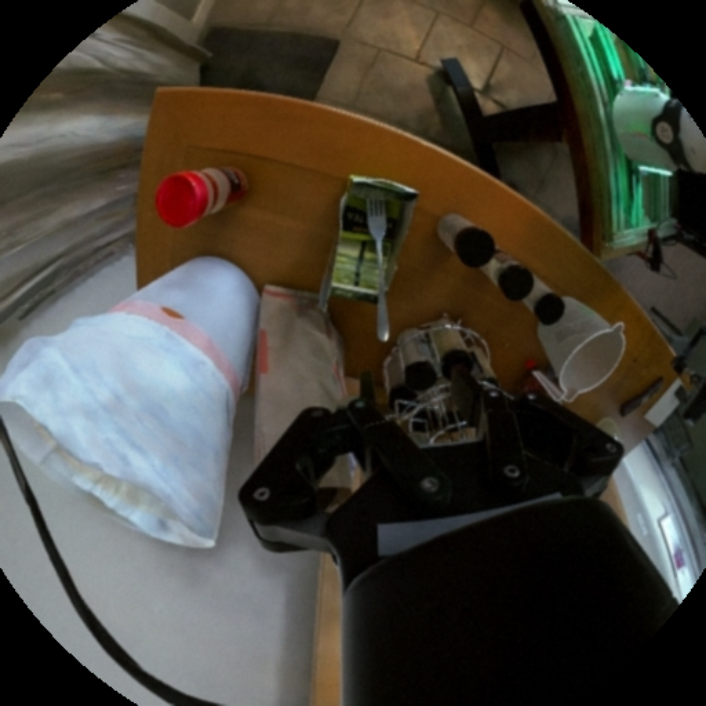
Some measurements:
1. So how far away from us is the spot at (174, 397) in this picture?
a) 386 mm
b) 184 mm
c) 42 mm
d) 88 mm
b) 184 mm
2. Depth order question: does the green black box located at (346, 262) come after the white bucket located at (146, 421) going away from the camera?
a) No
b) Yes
b) Yes
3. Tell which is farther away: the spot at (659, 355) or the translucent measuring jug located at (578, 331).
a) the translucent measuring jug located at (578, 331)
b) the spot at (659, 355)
b) the spot at (659, 355)
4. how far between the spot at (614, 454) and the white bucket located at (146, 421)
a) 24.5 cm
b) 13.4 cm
a) 24.5 cm
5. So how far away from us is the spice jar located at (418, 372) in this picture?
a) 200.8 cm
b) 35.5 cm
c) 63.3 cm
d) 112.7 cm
b) 35.5 cm
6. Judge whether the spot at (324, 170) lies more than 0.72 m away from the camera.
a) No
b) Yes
a) No
